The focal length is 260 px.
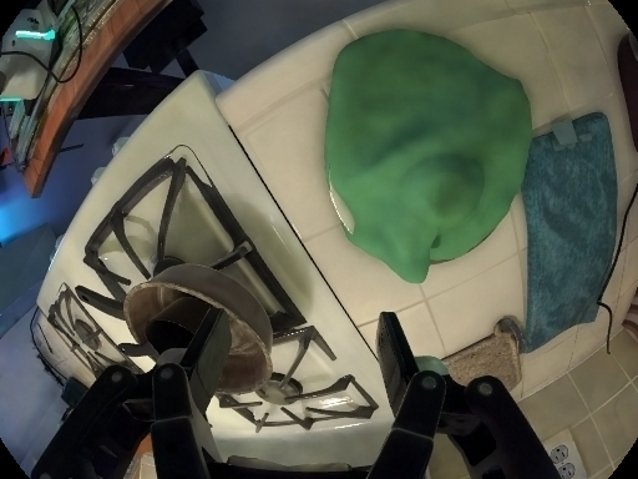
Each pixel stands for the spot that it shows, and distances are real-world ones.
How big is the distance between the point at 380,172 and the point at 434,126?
0.047 metres

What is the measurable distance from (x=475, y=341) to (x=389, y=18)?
0.347 m

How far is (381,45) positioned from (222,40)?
117.5cm

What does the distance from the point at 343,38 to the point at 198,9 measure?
0.958 m

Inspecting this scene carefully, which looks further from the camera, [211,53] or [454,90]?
[211,53]

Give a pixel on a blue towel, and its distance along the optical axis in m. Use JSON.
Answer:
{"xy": [566, 271], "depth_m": 0.199}

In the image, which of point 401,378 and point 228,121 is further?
point 228,121

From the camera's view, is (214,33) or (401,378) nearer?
(401,378)

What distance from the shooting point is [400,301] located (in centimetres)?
24.6

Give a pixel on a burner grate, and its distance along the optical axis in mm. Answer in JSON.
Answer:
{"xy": [127, 363], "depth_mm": 384}

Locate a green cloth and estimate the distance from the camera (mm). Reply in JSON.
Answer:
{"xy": [428, 111], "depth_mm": 146}

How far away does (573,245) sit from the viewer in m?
0.186

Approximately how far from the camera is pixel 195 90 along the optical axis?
181 millimetres

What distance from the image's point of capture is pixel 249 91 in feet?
0.589

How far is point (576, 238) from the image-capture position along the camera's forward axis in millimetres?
183

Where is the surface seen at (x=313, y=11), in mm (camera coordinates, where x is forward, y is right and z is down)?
(806, -24, -973)

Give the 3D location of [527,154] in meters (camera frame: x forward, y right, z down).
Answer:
(0.163, 0.179, -0.073)

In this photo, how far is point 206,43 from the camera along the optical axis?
2.908ft

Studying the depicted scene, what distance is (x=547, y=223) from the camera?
184 mm

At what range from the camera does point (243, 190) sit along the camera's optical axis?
219 millimetres
